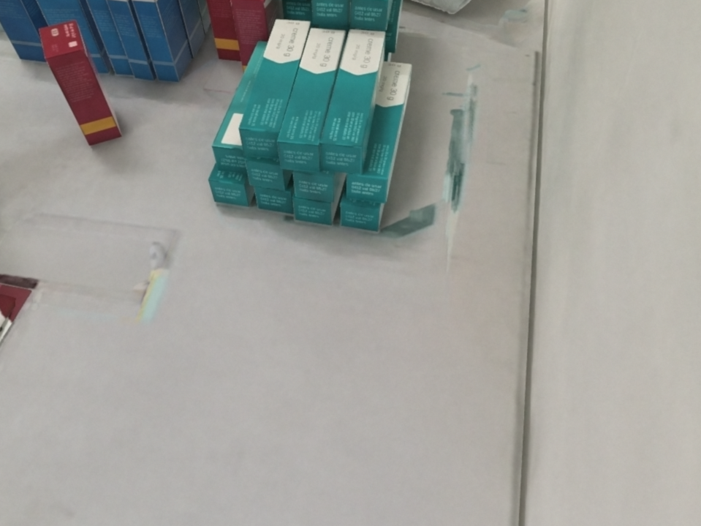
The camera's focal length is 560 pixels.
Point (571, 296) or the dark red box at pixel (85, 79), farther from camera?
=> dark red box at pixel (85, 79)
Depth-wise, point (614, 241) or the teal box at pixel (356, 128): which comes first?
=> point (614, 241)
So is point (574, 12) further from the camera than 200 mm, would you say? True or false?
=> True.
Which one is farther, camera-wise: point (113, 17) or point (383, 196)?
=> point (113, 17)
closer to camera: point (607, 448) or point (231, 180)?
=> point (607, 448)
